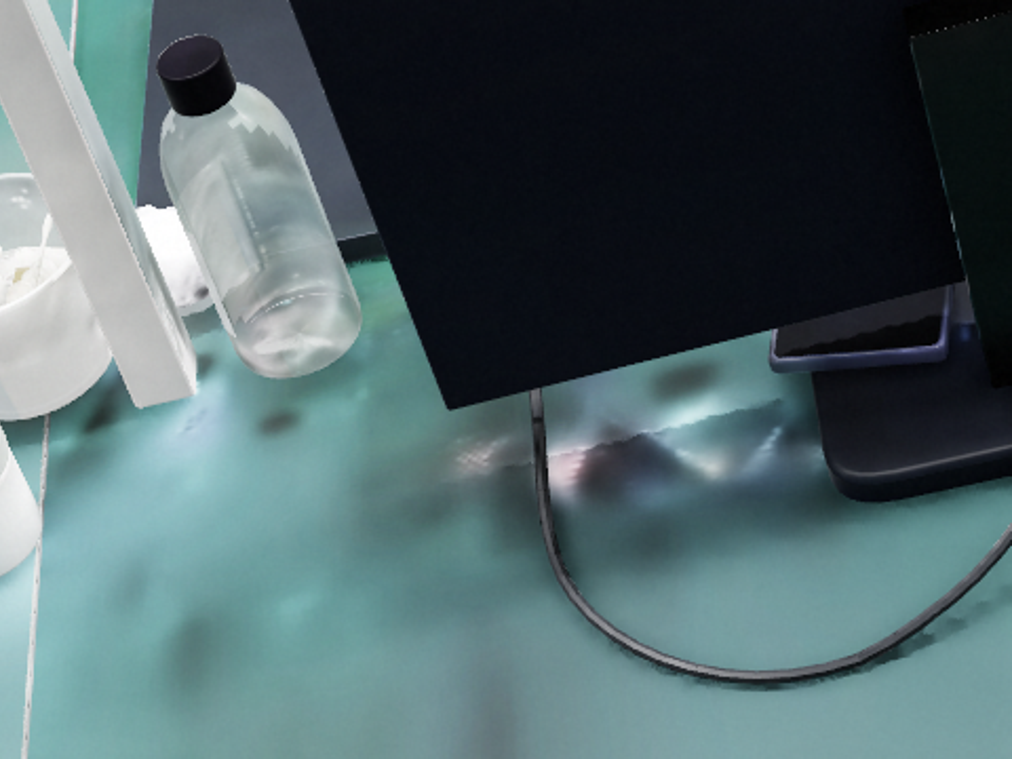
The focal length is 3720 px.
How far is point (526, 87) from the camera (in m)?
1.554
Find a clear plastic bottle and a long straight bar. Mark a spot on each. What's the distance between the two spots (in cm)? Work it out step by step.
Clear plastic bottle: at (260, 184), depth ≈ 173.9 cm
Long straight bar: at (13, 43), depth ≈ 168.2 cm
Gap in the image plane ≈ 12.6 cm
Depth gap = 173.9 - 168.2 = 5.7 cm
Distance = √(gap in the image plane² + depth gap²) = √(12.6² + 5.7²) = 13.8 cm
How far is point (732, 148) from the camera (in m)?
1.585
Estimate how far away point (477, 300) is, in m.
1.638
